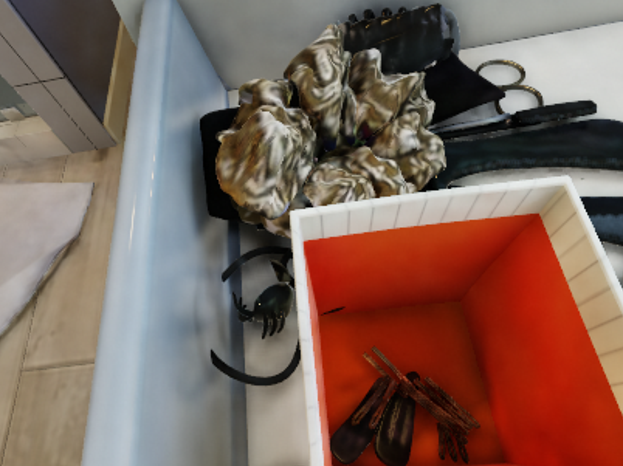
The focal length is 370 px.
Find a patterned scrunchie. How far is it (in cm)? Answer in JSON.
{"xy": [295, 158], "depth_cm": 14.7}
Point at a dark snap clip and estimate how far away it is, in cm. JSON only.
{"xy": [352, 442], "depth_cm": 15.0}
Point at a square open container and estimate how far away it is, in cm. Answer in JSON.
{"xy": [524, 316], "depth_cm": 11.8}
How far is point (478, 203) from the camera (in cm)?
9.9
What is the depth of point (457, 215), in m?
0.104
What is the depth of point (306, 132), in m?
0.152
